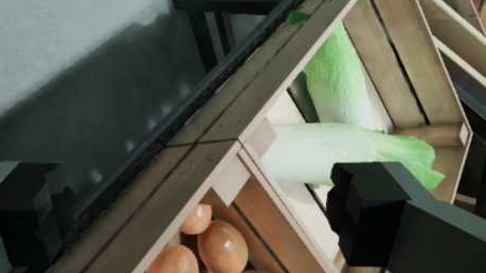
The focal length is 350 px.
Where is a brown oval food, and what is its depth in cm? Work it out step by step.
Location: (218, 236)
Endpoints: (206, 266), (239, 233)
Size in pixels = √((239 - 206)² + (266 - 233)²) = 47 px
Real size ≈ 4.9 cm
Depth = focal length · real size / size in pixels = 350 · 4.9 / 47 = 36.5 cm
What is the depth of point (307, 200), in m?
0.529
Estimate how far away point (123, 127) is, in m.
0.844
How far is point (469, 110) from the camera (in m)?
0.622
